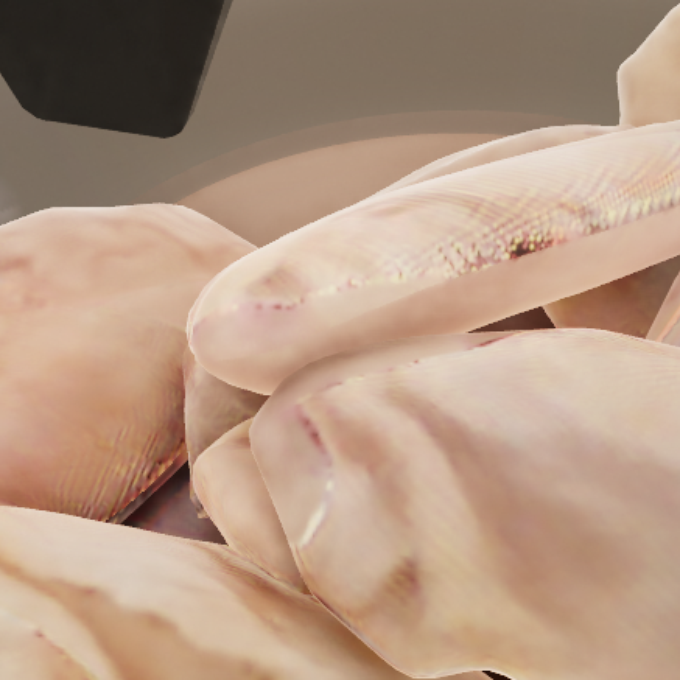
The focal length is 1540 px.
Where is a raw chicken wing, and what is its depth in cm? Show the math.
Position in the image: (621, 221)
Edge pixels: (471, 168), (518, 314)
Span in the image = √((518 - 471)² + (314 - 168)²) = 153 px
Physical span ≈ 1.9 cm
Distance = focal length · physical span / span in the image = 1540 · 1.9 / 153 = 19.1 cm
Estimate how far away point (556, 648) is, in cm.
15.2
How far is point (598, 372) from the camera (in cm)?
16.6
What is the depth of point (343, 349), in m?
0.172
